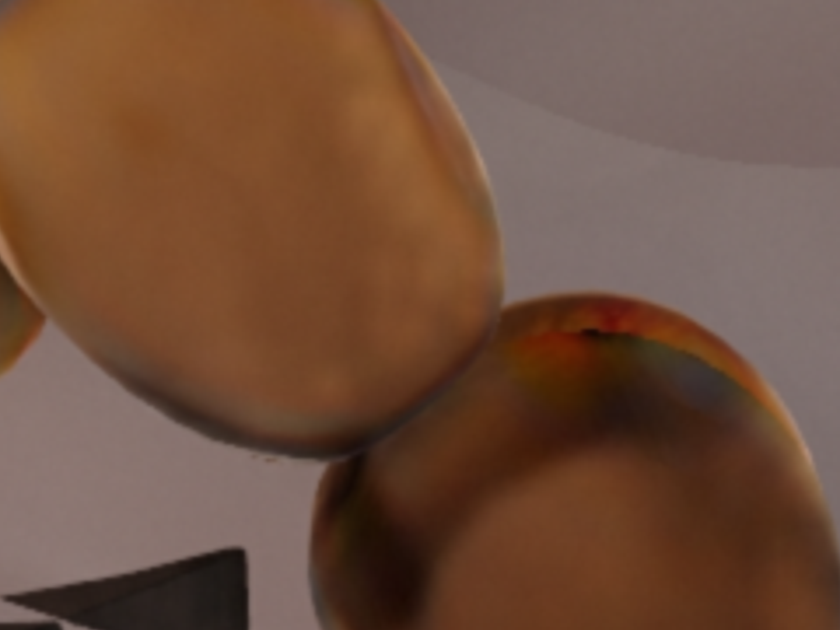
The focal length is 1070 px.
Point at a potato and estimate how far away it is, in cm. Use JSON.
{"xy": [358, 222], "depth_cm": 11.5}
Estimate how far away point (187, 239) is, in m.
0.111
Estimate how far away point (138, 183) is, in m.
0.109
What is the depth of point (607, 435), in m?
0.123
